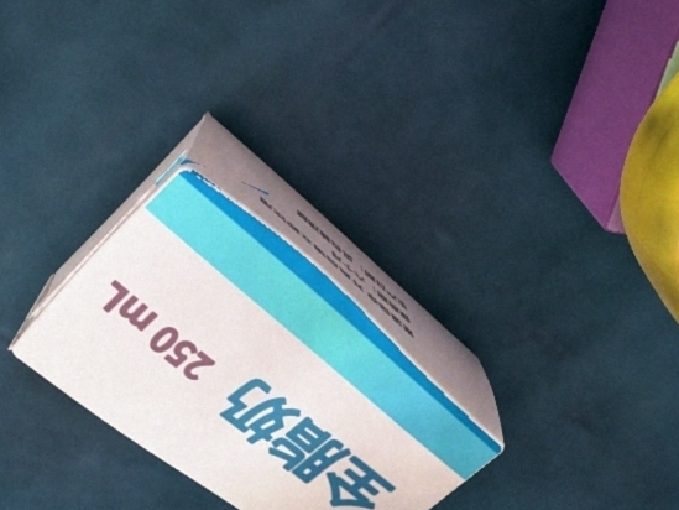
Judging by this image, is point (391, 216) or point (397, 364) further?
point (391, 216)

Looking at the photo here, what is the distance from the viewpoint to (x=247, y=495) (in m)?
0.22

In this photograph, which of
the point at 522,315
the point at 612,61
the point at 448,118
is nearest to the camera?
the point at 612,61

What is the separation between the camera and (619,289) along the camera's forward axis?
0.810 feet

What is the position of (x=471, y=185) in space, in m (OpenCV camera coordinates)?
(0.035, -0.018, 0.232)

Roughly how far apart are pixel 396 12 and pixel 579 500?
0.539 ft

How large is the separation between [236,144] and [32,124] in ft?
0.17

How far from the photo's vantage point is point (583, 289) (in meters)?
0.25

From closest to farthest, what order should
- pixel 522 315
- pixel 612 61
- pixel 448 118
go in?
pixel 612 61 < pixel 448 118 < pixel 522 315

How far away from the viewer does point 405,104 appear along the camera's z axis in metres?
0.22

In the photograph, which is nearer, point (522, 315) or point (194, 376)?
point (194, 376)

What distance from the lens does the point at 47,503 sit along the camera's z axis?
27.1 centimetres

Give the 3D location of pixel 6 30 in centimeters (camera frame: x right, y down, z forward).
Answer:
(-7.9, -5.4, 21.1)

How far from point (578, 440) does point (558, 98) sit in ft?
0.35

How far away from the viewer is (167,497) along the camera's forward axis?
272 mm

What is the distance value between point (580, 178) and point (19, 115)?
5.43 inches

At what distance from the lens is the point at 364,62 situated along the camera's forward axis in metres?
0.22

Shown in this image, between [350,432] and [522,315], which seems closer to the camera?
[350,432]

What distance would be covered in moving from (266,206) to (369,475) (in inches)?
2.85

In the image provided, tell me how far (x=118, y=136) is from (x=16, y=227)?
0.124 ft

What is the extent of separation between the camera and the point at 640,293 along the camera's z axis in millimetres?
248

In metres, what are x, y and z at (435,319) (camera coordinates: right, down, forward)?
(0.027, 0.018, 0.246)

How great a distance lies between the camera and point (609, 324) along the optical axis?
9.90 inches
